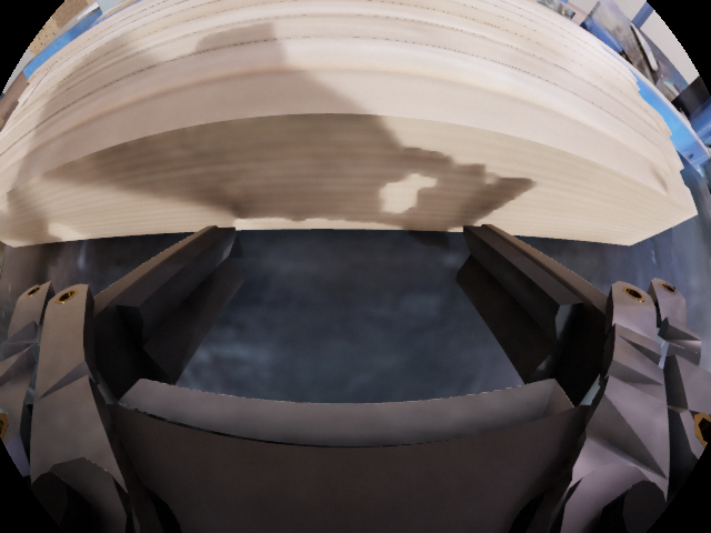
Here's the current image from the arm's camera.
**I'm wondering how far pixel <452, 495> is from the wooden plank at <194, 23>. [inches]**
About 6in.

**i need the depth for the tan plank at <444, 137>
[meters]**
About 0.06m.

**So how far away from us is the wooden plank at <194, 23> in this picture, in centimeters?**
About 6cm.

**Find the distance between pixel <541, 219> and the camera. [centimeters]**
About 10cm.

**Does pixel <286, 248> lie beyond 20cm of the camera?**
Nope.

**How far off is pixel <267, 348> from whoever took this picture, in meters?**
About 0.10m.

